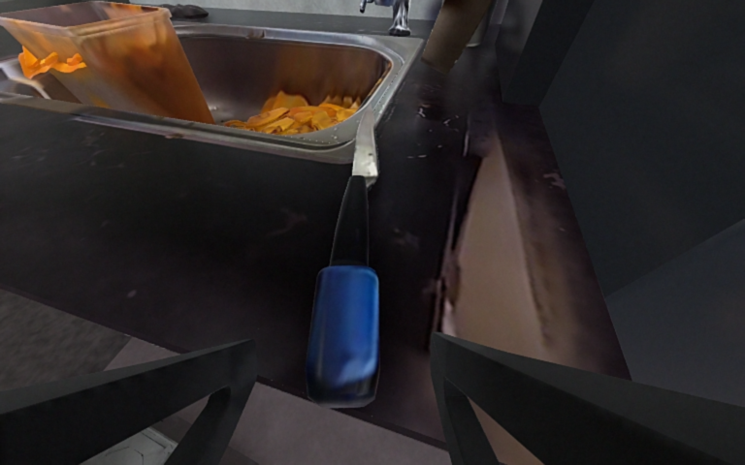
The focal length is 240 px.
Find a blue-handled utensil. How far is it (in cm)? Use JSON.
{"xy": [341, 370], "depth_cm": 7.0}
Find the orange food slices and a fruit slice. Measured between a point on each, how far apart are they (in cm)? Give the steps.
Orange food slices: at (27, 62), depth ≈ 30.8 cm
Fruit slice: at (264, 120), depth ≈ 31.5 cm
Gap in the image plane ≈ 30.8 cm
Depth gap = 31.5 - 30.8 = 0.7 cm
Straight-line distance = √(gap in the image plane² + depth gap²) = √(30.8² + 0.7²) = 30.8 cm
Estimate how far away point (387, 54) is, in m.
0.37
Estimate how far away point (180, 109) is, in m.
0.35
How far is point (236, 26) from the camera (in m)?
0.45
